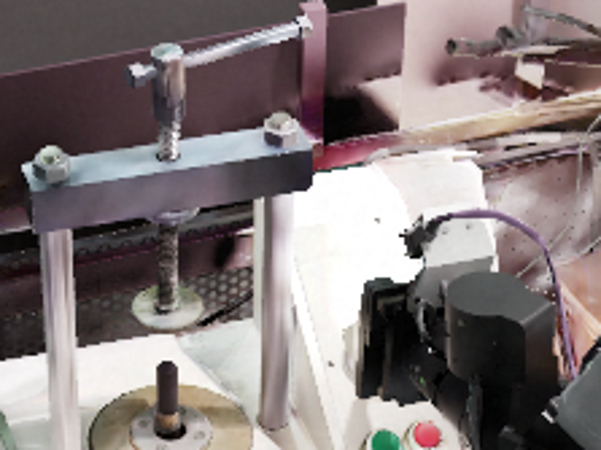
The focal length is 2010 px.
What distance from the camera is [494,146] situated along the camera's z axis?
1.883 metres

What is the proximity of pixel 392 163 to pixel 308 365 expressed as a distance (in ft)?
0.700

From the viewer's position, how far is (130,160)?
152.6cm

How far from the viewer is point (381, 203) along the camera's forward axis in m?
1.733

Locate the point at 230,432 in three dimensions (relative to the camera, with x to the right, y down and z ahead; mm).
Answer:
(-59, 175, 1697)

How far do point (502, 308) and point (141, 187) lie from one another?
1.000ft

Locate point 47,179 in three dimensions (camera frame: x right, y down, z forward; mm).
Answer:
(-189, -34, 1494)

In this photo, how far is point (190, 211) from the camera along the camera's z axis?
5.062 ft

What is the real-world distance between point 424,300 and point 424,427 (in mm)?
194

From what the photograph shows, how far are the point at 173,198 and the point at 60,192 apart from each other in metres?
0.090

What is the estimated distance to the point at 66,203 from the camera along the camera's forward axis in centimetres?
150.3

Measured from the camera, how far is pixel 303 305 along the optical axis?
5.515 ft

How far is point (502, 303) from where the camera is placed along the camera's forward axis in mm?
1383

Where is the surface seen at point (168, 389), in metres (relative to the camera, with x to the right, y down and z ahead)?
(-0.109, 0.135, 1.651)

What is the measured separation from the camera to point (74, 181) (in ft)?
4.922

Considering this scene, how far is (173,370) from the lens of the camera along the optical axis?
1645mm
